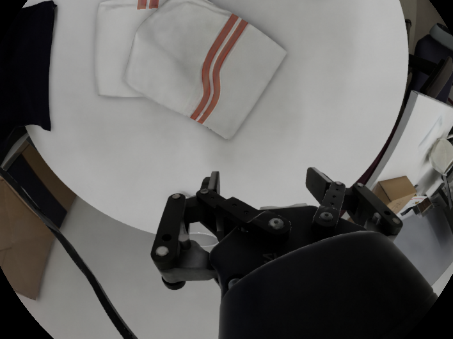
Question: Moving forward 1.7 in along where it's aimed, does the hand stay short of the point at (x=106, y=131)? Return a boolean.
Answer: True

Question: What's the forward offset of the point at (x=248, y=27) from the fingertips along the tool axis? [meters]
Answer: 0.037 m

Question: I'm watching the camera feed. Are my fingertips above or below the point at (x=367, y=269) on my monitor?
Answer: Above

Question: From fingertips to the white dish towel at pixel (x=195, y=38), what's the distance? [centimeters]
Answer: 15.9 cm

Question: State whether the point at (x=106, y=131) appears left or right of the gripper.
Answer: Left

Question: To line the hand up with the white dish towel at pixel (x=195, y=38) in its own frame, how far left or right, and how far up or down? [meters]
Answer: Left: 0.069 m and up: 0.141 m

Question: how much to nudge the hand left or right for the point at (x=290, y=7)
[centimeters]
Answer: Right: 4.3 cm

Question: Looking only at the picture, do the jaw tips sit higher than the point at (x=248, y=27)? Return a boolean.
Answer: False

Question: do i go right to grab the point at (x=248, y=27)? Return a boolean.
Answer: False

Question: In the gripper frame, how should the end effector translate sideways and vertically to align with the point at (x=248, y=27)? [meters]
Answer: Left: 0.012 m and up: 0.160 m

